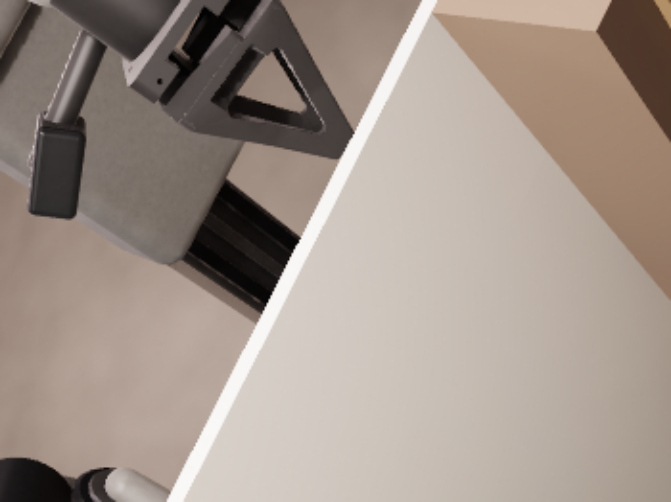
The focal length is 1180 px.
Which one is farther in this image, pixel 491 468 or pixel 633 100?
pixel 491 468

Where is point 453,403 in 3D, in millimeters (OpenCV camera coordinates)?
(37, 49, 378)

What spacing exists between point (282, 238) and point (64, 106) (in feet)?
2.65

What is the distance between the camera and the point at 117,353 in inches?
93.45

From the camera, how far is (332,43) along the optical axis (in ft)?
7.96

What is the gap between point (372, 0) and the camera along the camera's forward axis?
7.920ft

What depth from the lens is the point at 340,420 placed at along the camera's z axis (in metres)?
0.34

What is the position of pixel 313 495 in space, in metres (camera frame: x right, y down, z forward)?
(-0.006, 0.070, 0.337)

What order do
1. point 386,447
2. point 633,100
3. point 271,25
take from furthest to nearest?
point 271,25, point 386,447, point 633,100

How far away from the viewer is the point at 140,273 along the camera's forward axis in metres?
2.44

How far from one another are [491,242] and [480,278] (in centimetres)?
1.2

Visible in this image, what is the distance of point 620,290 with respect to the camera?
44.0 centimetres

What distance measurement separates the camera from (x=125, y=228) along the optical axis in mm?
1031

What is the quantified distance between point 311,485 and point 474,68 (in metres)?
0.13

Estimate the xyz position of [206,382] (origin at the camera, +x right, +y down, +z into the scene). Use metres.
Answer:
(-0.244, 0.248, 2.207)

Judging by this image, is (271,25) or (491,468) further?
(271,25)

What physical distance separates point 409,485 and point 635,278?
13.1 centimetres

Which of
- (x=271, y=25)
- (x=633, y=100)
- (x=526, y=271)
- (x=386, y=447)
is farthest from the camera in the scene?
(x=271, y=25)

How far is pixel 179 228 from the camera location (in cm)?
106.9

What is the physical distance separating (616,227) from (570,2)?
0.444ft

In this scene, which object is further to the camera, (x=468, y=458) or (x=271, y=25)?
(x=271, y=25)

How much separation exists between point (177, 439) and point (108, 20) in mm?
1744

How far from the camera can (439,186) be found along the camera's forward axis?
34.7cm
